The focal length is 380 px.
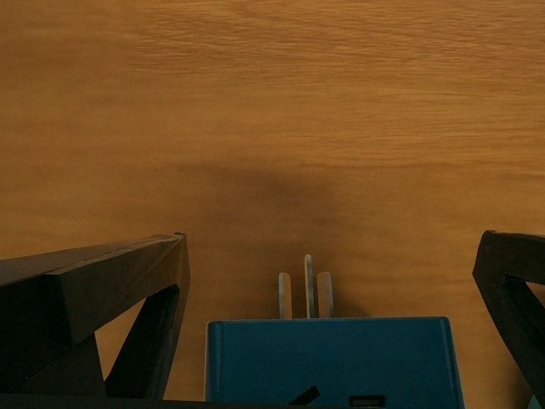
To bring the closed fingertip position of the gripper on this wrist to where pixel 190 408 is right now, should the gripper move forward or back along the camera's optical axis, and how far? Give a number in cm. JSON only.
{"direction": "back", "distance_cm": 8.1}

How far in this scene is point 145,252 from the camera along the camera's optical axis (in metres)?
0.07

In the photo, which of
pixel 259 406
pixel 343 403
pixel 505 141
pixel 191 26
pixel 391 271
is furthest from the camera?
pixel 191 26

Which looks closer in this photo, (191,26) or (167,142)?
(167,142)

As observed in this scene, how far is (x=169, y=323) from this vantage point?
8.7 cm

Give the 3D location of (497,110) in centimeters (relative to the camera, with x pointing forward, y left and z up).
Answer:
(18.1, -10.8, 4.5)

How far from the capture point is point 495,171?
17.0 cm

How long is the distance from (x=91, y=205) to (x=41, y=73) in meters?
0.08

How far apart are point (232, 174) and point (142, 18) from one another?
0.10 m

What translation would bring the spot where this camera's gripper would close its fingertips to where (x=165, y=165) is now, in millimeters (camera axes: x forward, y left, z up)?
(69, 64, 32)

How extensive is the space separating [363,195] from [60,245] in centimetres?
13.1

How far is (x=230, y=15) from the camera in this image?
0.656ft

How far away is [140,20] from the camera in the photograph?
0.651 feet

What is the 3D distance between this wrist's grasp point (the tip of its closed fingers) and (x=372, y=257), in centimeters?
6.1

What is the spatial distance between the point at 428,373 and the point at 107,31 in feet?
0.68

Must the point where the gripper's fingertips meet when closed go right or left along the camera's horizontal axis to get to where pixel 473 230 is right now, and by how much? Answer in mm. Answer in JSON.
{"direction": "right", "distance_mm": 69}

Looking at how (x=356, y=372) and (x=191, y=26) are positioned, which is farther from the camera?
(x=191, y=26)

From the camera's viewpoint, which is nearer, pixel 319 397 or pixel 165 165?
pixel 319 397

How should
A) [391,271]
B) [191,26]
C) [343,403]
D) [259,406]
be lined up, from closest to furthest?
1. [259,406]
2. [343,403]
3. [391,271]
4. [191,26]

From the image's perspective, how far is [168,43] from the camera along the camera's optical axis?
0.19 meters

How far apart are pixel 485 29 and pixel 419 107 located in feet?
0.21

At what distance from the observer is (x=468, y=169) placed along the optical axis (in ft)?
0.56

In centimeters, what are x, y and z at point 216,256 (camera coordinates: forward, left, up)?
(15.6, 2.3, -2.2)

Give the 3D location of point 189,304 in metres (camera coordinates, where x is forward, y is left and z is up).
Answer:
(0.149, 0.033, -0.040)

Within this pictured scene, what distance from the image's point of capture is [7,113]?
178 mm

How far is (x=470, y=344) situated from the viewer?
0.476ft

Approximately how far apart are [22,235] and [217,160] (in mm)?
89
